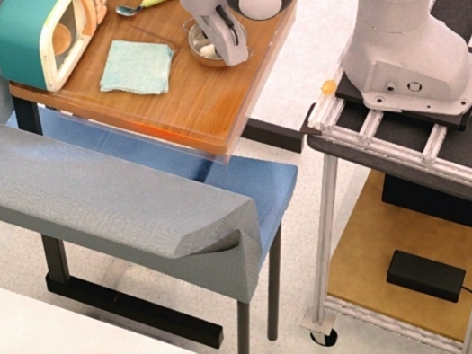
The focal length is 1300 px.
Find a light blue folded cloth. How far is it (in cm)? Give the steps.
Pixel: (146, 59)
Edge pixels: (105, 65), (169, 71)
Span in the image = sqrt((169 - 105)^2 + (71 - 65)^2) = 64 px
Physical span ≈ 10.9 cm
Distance from the camera = focal length * physical span / span in the image = 1300 * 10.9 / 64 = 221.4 cm
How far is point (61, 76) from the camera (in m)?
2.140
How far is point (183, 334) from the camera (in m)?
2.606
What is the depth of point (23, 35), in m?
2.052
